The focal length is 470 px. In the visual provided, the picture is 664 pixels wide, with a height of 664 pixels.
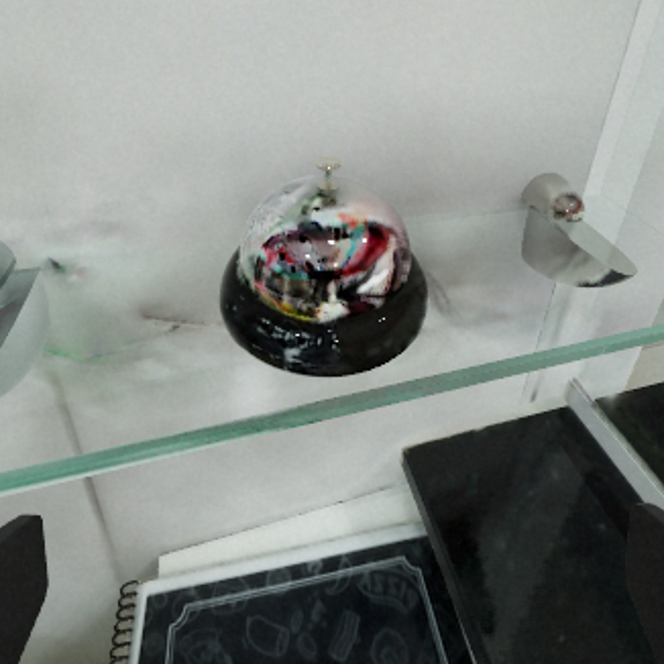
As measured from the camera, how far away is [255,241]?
178 mm

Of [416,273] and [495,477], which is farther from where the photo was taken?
[495,477]

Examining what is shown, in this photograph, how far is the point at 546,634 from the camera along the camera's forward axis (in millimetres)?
350

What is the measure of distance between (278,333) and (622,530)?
32.0 cm

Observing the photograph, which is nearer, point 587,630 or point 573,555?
point 587,630

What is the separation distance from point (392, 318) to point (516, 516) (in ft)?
0.84

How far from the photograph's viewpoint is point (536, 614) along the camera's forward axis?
35.5 cm

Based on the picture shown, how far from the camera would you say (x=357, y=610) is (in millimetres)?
406

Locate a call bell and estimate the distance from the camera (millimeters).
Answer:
(320,247), 168 millimeters

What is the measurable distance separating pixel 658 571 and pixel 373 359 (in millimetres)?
113

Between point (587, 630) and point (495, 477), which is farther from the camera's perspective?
point (495, 477)

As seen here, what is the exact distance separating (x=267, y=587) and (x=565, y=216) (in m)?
0.32

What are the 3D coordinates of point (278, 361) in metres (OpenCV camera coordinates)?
(-0.019, 0.003, 0.186)

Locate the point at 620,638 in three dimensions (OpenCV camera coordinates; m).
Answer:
(0.166, 0.151, 0.349)

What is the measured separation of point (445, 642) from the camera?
0.40 metres

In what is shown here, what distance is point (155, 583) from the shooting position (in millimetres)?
411

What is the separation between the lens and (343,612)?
1.328 ft

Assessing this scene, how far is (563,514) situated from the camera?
0.39 meters
